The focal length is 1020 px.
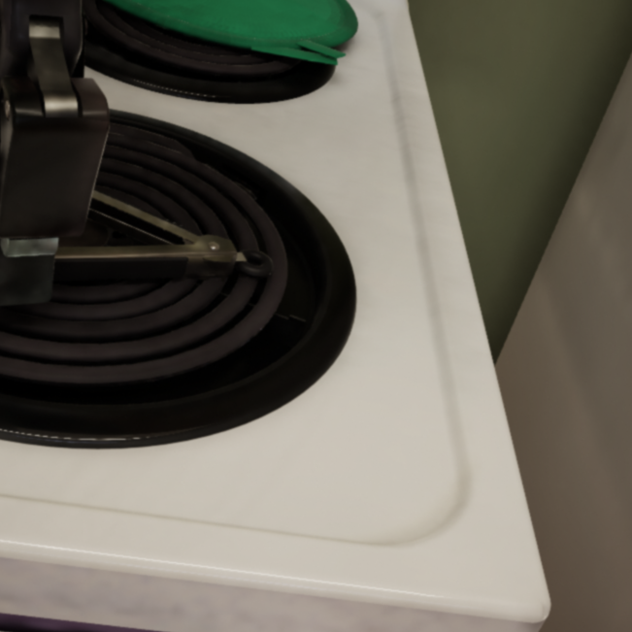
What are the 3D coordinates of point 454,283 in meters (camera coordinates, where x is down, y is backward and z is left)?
(-0.015, -0.486, -0.066)

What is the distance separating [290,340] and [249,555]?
0.416 feet

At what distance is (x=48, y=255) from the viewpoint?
364 mm

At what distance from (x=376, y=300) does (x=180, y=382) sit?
107 millimetres

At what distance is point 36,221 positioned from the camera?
32.0cm

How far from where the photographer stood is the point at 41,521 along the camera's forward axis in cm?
32.4

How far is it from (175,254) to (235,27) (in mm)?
258

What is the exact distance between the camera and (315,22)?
0.674m

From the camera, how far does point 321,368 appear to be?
41.8 cm

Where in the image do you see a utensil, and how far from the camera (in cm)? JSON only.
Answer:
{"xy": [156, 232], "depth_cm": 44.4}

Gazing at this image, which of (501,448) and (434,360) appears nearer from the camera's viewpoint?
(501,448)

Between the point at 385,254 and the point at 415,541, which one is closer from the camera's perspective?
the point at 415,541

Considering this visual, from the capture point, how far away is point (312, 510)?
0.361 m

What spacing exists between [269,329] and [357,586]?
13.9 cm

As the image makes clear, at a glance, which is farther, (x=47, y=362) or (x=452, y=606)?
(x=47, y=362)

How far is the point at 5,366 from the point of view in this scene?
1.214 feet

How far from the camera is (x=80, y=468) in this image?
1.155 ft

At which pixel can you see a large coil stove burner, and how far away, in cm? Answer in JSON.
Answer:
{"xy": [125, 320], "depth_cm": 40.4}

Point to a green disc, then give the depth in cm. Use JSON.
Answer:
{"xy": [307, 19], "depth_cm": 67.4}

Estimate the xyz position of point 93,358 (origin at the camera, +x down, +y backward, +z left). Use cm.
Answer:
(1.6, -38.5, 8.3)
